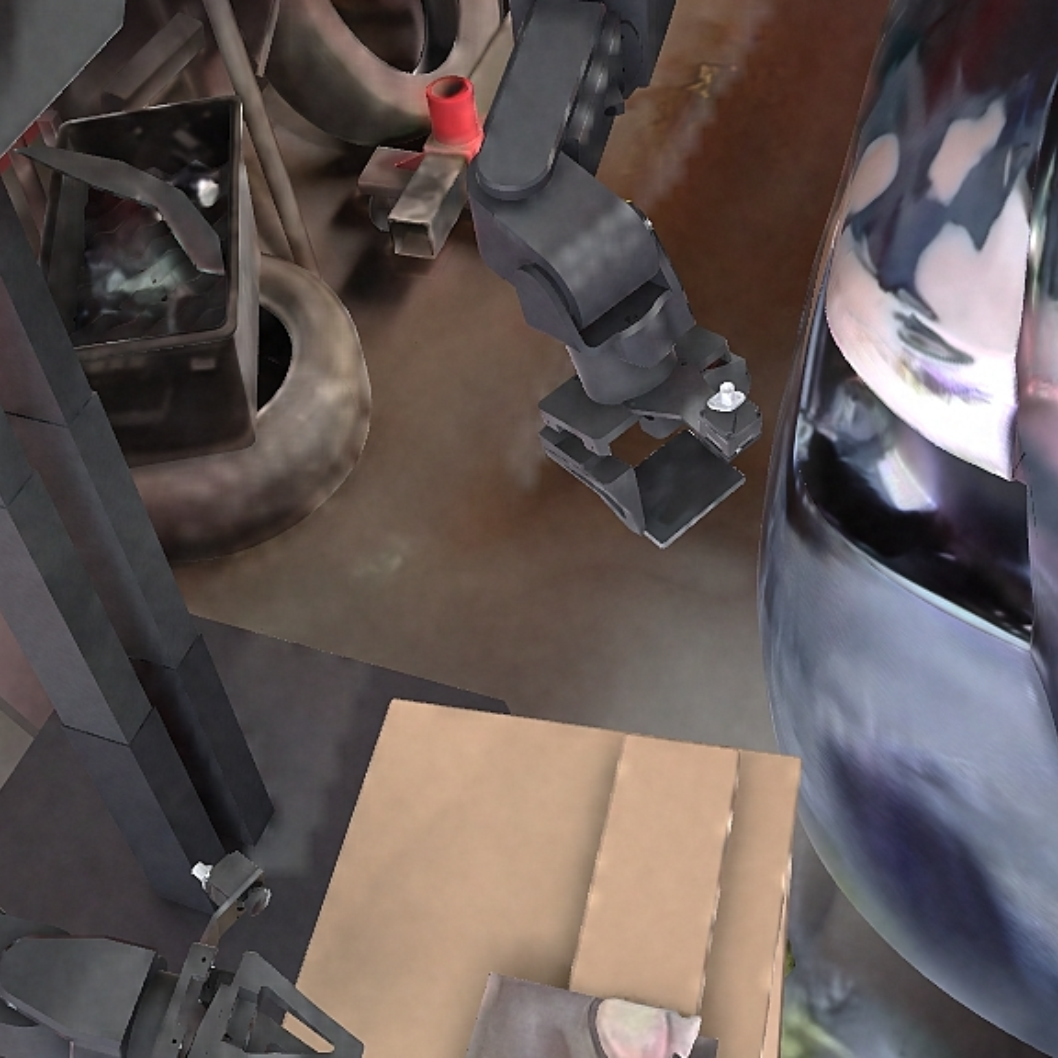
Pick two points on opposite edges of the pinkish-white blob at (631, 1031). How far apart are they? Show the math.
Real span ≈ 5.8 cm
Edges: (595, 1024), (692, 1043)
Apparent span = √((692 - 595)² + (1043 - 1024)²) = 99 px
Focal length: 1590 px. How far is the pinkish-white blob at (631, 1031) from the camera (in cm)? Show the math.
Distance from the camera = focal length · real span / apparent span = 1590 · 5.8 / 99 = 93.2 cm
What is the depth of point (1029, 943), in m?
1.34
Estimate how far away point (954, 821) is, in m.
1.29
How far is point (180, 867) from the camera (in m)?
1.72
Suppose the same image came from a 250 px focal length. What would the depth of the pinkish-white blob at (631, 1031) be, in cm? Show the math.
Distance from the camera = focal length · real span / apparent span = 250 · 5.8 / 99 = 14.6 cm
